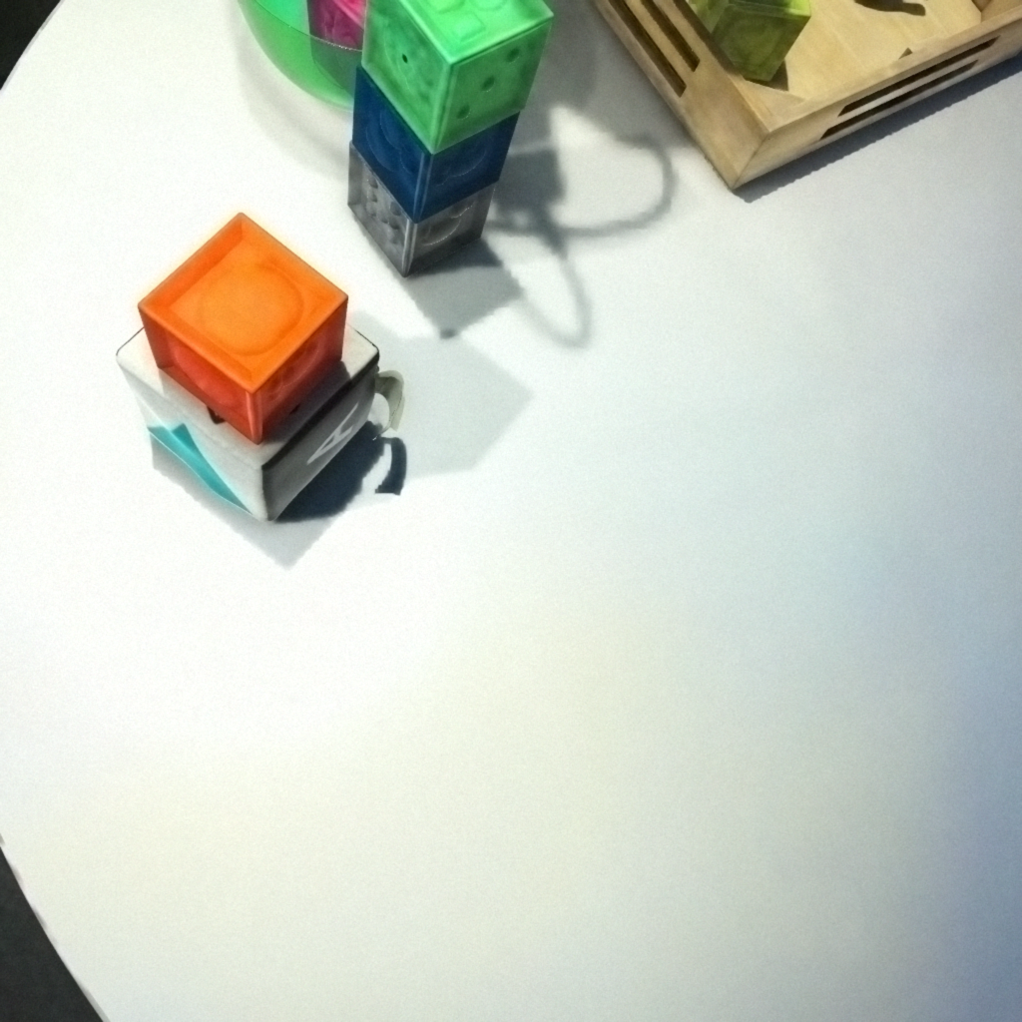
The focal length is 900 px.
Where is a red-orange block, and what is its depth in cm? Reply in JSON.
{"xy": [203, 333], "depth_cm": 32.6}
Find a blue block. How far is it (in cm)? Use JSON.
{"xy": [391, 162], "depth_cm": 42.8}
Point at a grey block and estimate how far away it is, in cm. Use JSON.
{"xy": [426, 239], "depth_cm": 47.3}
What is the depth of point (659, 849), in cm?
43.0
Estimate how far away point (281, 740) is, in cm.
40.9
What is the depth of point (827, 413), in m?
0.53
